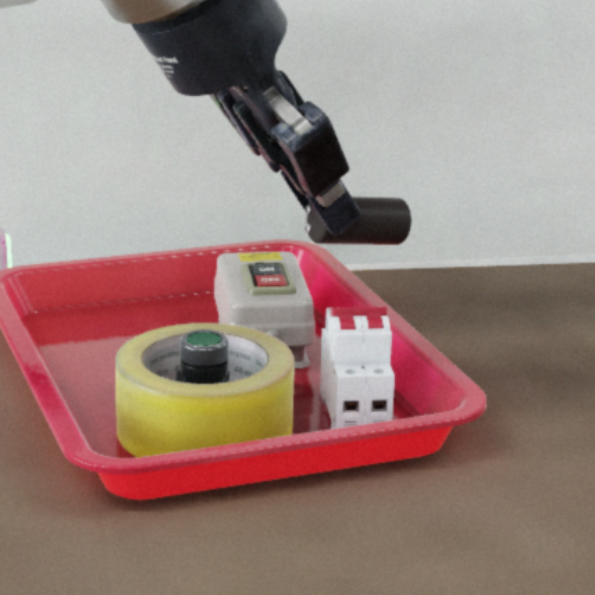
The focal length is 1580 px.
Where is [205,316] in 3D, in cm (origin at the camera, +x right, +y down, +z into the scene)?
(-6.9, 1.4, 117.2)

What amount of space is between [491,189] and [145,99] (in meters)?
0.432

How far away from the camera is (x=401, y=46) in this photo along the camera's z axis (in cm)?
181.0

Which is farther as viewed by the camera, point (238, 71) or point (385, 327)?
point (385, 327)

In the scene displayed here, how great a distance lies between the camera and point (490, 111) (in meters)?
1.860

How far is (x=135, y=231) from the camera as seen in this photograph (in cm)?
183.6

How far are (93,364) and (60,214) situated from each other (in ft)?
2.463

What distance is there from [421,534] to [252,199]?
0.996m

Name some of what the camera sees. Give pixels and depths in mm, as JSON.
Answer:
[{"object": "white circuit breaker", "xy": [357, 335], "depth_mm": 977}]

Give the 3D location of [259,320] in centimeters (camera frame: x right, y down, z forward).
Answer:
(-2.6, 1.6, 106.6)

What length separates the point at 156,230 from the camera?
1.840m

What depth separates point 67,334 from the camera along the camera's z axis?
1.134 meters

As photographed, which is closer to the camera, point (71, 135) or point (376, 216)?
point (376, 216)

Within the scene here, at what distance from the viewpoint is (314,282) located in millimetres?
1196

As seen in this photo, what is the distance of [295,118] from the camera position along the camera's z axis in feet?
2.809

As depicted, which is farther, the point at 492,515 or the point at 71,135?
the point at 71,135

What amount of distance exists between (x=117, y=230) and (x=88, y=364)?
75.8 centimetres

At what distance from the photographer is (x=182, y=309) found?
118.3 centimetres
